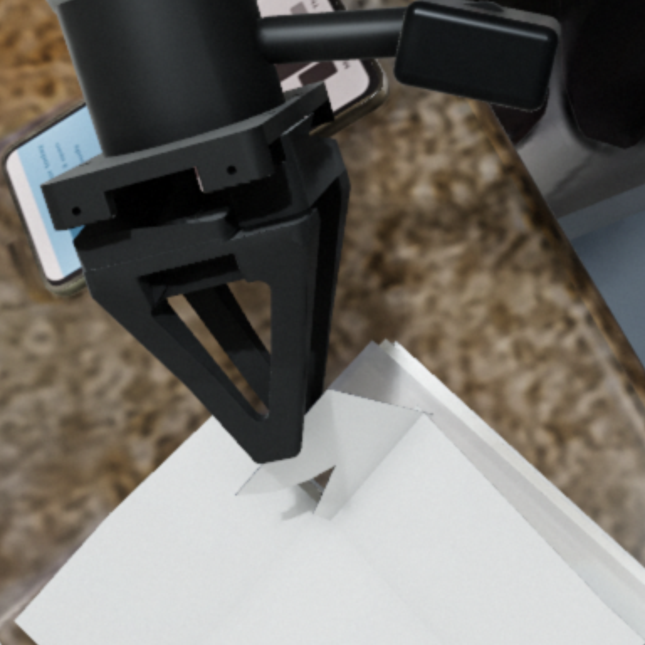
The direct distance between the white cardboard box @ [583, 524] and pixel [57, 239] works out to 0.252 m.
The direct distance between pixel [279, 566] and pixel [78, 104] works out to 0.233 m.
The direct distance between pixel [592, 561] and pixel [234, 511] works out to 0.125 m.
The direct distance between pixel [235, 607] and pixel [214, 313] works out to 0.112 m.
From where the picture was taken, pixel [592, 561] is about 0.452 m away.
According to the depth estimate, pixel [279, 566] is 0.473 m from the camera.
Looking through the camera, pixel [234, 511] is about 0.474 m away.
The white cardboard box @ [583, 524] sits 0.460 m from the camera.
